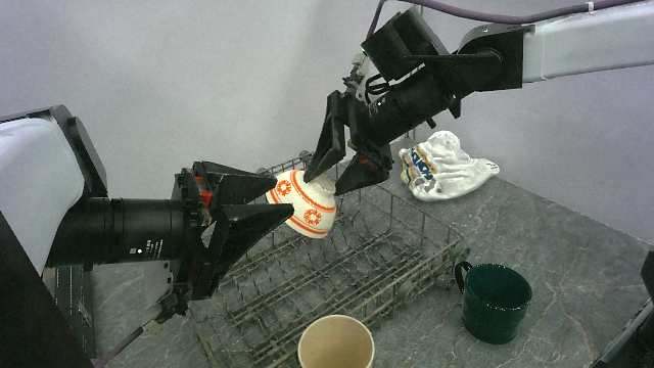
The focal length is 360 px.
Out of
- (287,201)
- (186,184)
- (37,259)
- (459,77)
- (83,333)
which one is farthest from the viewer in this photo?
(83,333)

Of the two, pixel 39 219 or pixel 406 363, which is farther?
pixel 406 363

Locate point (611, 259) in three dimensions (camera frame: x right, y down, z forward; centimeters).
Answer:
(52.3, 13.8, 66.9)

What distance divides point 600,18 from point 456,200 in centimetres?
56.3

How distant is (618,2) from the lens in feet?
1.092

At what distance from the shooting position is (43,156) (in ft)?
0.639

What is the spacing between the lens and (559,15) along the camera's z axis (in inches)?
13.64

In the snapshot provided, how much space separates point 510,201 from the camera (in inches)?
33.01

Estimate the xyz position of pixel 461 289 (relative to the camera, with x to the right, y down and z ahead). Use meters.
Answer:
(0.224, 0.176, 0.607)

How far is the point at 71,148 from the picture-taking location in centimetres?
23.4

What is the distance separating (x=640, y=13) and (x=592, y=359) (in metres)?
0.453

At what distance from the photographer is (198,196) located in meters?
0.317

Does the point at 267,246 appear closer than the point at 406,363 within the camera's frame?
No

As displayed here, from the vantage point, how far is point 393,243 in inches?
28.71

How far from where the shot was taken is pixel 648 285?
18.54 inches

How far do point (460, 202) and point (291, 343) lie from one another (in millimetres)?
505

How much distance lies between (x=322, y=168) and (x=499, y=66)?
0.229 metres
